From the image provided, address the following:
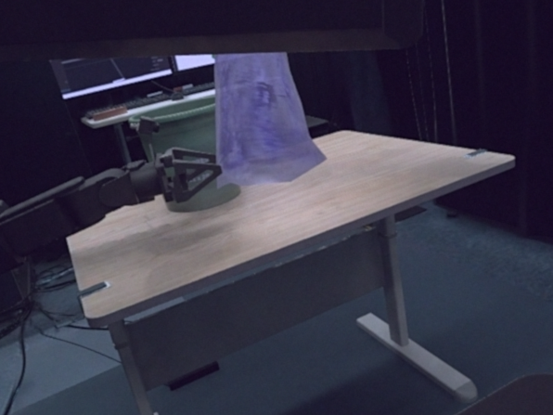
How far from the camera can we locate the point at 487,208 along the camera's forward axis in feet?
7.095

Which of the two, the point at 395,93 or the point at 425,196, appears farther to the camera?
the point at 395,93

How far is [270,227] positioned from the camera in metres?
0.855

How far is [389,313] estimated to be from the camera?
146.6cm

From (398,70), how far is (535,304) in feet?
4.527

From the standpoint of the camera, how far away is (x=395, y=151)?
1.149 meters

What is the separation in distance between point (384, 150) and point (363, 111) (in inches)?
54.51

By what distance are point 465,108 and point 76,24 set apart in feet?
6.541

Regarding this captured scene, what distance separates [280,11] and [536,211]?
191.1 cm

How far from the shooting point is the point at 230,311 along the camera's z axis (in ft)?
4.056

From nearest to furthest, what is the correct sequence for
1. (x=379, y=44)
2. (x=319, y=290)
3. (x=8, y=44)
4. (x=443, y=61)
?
(x=379, y=44), (x=8, y=44), (x=319, y=290), (x=443, y=61)

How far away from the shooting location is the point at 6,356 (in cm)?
189.6

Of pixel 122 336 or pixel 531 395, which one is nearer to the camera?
pixel 531 395

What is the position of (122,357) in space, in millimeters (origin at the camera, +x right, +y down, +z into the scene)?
(-334, 327, 1100)

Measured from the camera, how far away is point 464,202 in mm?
2276

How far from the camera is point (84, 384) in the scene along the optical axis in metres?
1.633

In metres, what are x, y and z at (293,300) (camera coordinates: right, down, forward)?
(0.044, 0.240, 1.310)
